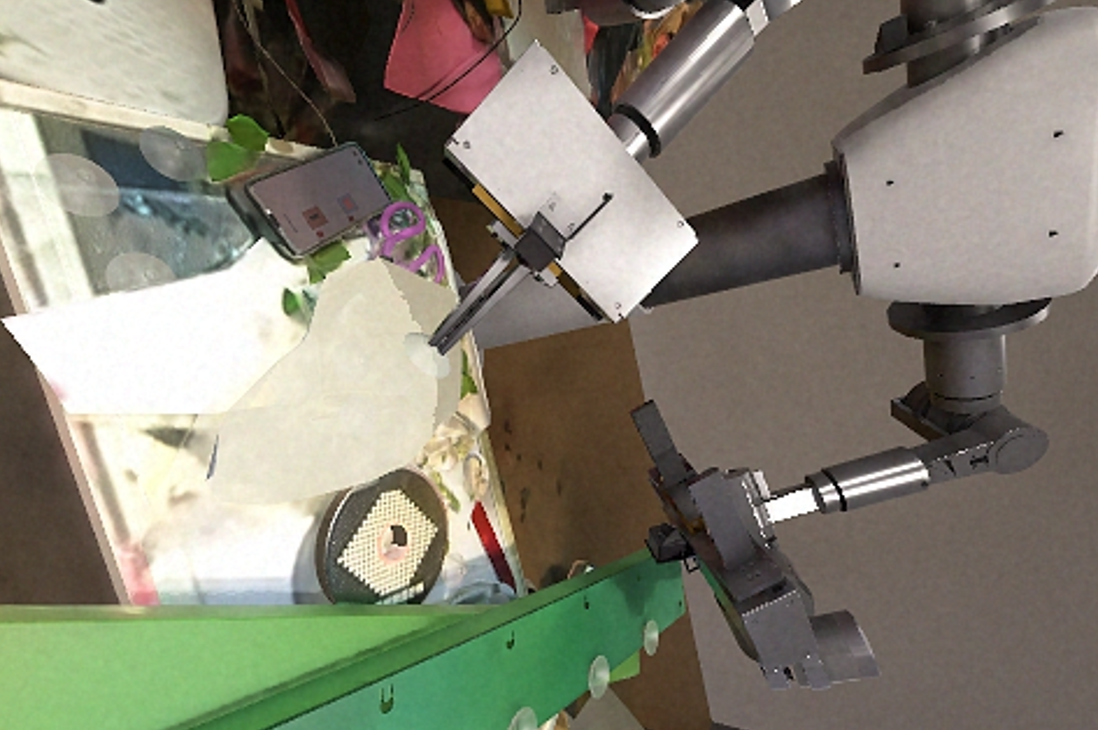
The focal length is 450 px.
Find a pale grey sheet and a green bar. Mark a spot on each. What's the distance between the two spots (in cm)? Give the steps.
Pale grey sheet: pixel (368, 380), depth ≈ 41.5 cm
Green bar: pixel (66, 673), depth ≈ 25.1 cm
Difference in the image plane ≈ 19.7 cm
Depth difference = 41.5 − 25.1 = 16.4 cm
Straight-line distance = √(difference in the image plane² + depth difference²) = √(19.7² + 16.4²) = 25.6 cm
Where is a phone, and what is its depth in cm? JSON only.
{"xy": [294, 201], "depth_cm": 43.4}
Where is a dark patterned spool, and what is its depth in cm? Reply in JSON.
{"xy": [380, 531], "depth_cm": 44.5}
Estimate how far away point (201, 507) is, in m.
0.35
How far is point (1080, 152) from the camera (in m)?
0.48
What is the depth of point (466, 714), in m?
0.39
